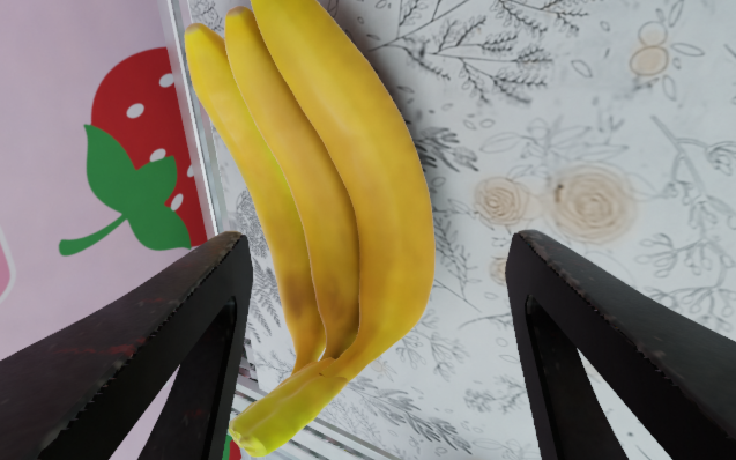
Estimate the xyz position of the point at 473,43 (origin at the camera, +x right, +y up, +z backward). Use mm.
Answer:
(48, 85, -223)

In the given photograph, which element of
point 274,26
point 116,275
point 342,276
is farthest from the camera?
point 116,275

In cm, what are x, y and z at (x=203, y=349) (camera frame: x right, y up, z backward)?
(-3.0, -2.2, -9.1)

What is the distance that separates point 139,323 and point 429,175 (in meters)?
0.215

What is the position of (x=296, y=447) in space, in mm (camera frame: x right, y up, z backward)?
(-67, -203, -463)

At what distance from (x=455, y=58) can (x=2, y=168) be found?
273 mm

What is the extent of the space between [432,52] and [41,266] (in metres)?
0.287

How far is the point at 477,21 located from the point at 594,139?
73 mm

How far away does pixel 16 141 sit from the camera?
299mm

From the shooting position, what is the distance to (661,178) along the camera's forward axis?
20.5cm

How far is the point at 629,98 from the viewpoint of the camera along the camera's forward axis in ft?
0.654

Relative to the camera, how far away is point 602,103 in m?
0.205

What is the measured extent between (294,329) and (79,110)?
20.9 centimetres

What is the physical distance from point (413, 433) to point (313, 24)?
0.938 ft

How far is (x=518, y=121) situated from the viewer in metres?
0.227

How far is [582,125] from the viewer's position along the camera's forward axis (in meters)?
0.213

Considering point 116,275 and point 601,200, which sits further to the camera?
point 116,275

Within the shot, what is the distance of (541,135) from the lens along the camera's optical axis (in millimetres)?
224

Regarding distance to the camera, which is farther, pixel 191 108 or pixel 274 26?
pixel 191 108

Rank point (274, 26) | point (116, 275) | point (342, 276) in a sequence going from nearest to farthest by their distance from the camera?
point (274, 26) → point (342, 276) → point (116, 275)

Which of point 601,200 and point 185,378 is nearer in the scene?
point 185,378

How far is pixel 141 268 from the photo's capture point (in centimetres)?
39.6

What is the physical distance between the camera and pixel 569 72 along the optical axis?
0.207 meters
